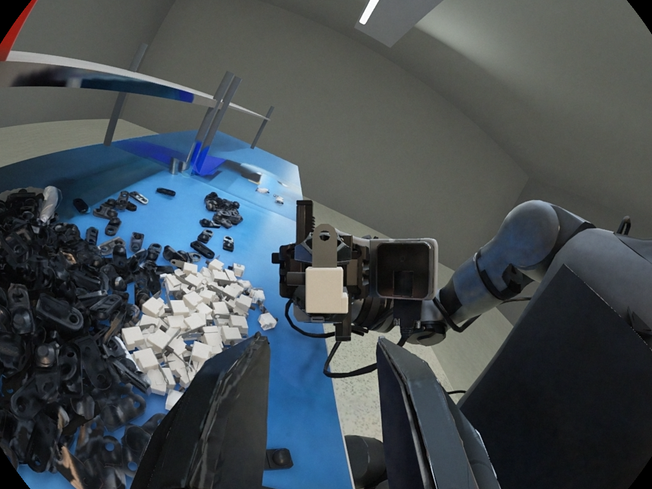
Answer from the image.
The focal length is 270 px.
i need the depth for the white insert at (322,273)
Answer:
98 millimetres
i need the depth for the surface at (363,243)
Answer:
210 millimetres
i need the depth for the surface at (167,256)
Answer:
314 millimetres
